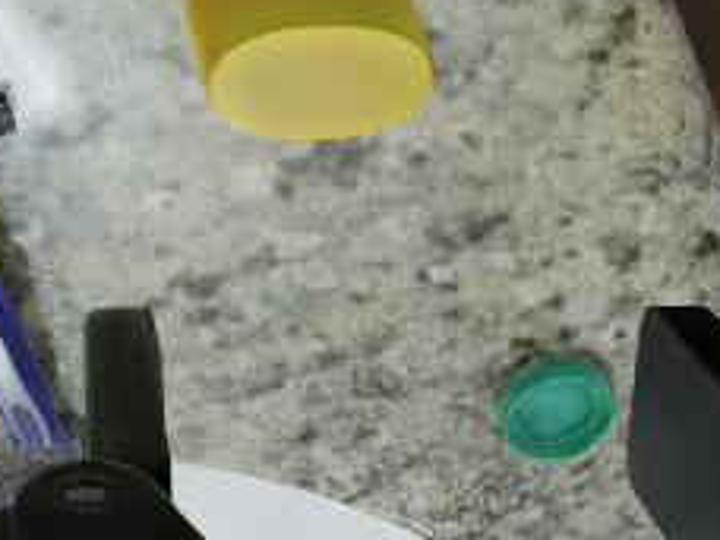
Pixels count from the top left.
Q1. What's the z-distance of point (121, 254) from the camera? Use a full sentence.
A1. In this image, the depth of point (121, 254) is roughly 387 mm.

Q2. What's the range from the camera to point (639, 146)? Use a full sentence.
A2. The distance from the camera to point (639, 146) is 394 mm.

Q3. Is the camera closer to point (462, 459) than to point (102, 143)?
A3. No

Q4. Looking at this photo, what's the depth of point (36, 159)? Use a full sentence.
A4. Point (36, 159) is at a depth of 367 mm.

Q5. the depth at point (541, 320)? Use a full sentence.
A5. Relative to the camera, point (541, 320) sits at a depth of 422 mm.

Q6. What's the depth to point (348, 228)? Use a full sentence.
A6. The range from the camera to point (348, 228) is 394 mm.

